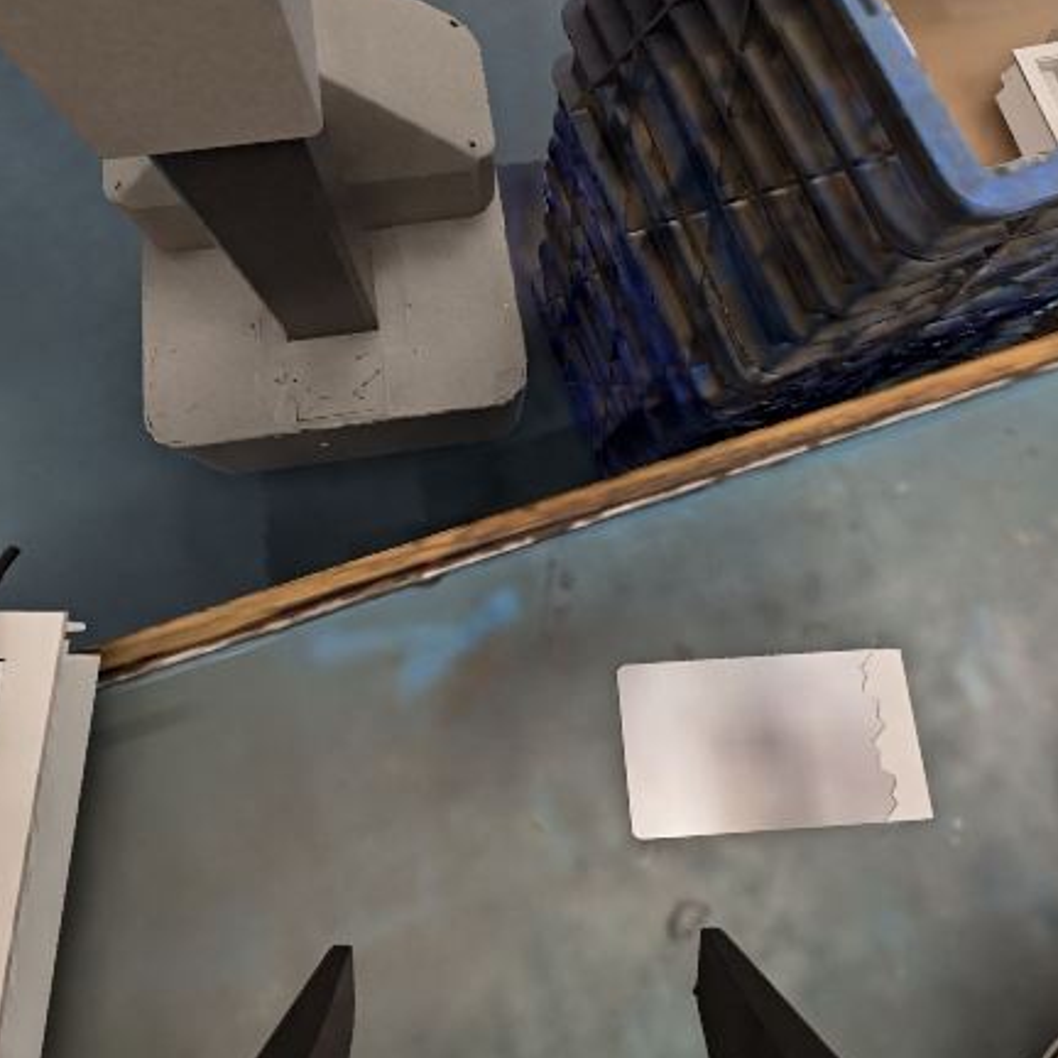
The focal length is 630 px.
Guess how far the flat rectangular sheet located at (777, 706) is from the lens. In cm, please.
20.1 centimetres
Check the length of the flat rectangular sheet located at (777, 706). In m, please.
0.093 metres
